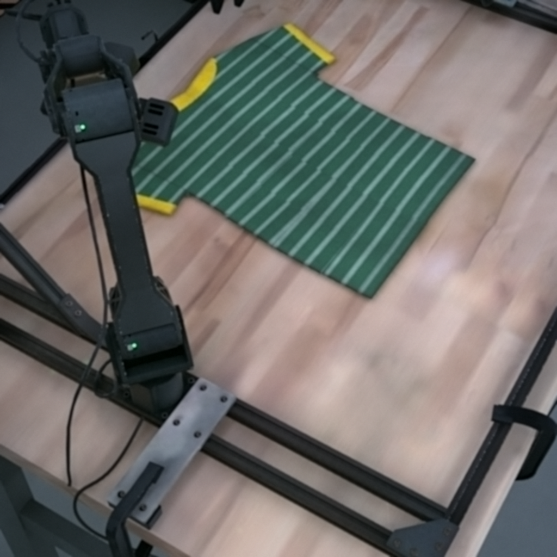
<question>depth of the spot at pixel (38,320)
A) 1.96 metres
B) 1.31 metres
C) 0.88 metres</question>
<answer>B</answer>
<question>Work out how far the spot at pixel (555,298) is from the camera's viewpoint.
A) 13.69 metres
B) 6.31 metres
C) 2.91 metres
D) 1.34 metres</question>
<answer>D</answer>
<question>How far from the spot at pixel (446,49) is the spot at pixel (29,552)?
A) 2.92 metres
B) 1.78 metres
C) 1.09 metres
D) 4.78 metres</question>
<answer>C</answer>
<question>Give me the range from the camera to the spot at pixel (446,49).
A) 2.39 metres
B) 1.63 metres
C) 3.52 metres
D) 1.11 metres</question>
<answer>B</answer>
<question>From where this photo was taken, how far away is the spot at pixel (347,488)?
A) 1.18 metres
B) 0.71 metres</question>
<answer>A</answer>
